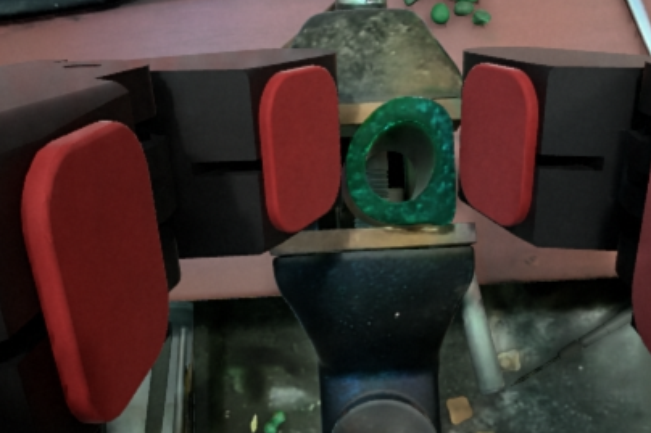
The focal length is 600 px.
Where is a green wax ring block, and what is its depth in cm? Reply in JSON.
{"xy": [419, 127], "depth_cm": 15.2}
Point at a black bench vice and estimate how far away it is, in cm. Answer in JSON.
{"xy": [353, 293], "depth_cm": 17.7}
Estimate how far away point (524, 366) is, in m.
0.464
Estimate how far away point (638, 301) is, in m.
0.091
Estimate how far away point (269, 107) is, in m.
0.116
